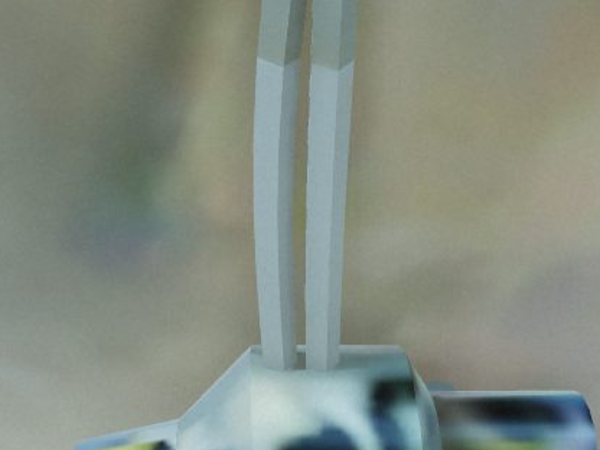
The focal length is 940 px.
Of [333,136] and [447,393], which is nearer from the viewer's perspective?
[333,136]

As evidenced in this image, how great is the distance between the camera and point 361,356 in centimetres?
9.3

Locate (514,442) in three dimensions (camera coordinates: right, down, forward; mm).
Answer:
(21, 21, 92)

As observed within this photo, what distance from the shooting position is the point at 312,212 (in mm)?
79

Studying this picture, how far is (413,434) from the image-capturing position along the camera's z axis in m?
0.087

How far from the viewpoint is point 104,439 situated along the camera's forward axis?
3.74 inches

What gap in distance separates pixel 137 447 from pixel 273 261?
2.6 cm

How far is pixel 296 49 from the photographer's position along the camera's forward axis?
6.9 centimetres

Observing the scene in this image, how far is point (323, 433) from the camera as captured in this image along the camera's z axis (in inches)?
3.40

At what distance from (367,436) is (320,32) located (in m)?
0.039

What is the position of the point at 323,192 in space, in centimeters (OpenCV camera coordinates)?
(0.2, -0.3, 7.7)

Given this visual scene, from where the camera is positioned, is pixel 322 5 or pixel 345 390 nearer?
pixel 322 5

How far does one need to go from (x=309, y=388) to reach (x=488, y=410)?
0.019 m

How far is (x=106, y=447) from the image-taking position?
0.308ft

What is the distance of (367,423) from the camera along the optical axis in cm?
8.7

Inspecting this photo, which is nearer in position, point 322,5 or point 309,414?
point 322,5

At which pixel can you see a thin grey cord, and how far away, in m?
(325,215), 0.078 m
